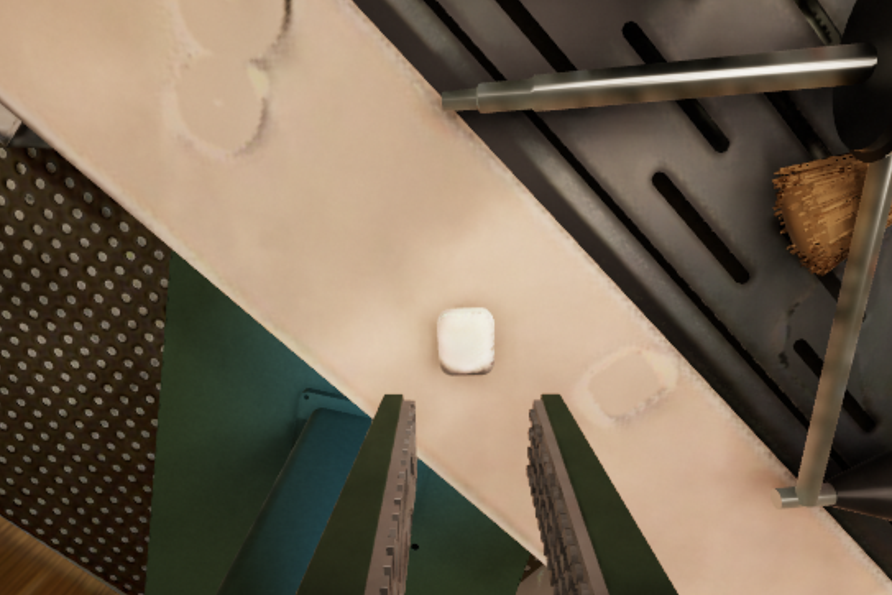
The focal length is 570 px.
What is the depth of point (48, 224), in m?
0.98
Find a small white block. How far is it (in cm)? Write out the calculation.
Location: (462, 329)
Opposite edges: (465, 307), (465, 376)
Span in the image = 376 − 307 = 69 px
True span ≈ 2.1 cm
Depth = focal length × true span / span in the image = 570 × 2.1 / 69 = 17.3 cm
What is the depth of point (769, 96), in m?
0.18
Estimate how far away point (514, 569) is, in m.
0.83
